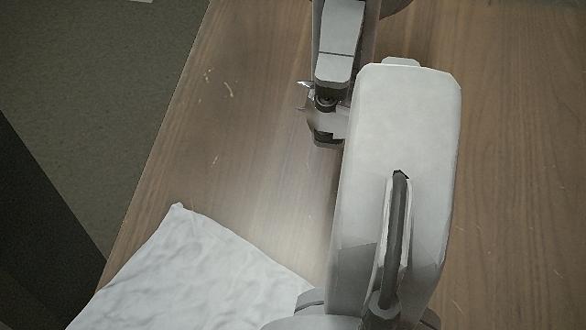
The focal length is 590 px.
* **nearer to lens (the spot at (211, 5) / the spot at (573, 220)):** The spot at (573, 220)
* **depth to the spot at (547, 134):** 55.0 centimetres
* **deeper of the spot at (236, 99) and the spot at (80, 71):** The spot at (80, 71)
